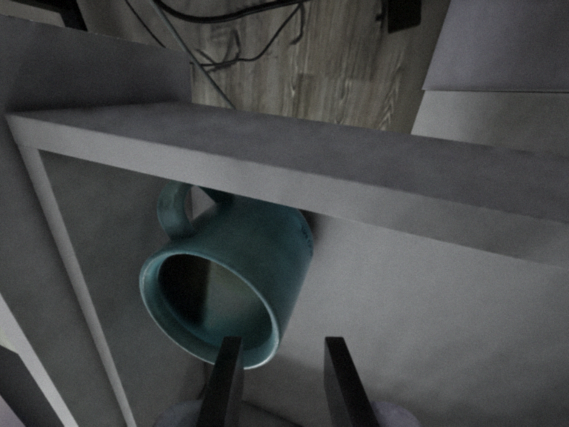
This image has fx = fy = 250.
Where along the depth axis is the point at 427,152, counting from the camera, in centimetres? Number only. 10.9
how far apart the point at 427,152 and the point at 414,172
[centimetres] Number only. 3.9
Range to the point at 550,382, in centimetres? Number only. 18.6
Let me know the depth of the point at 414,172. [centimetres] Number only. 7.9
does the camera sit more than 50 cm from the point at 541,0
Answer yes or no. No.
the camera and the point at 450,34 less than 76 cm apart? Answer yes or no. Yes.
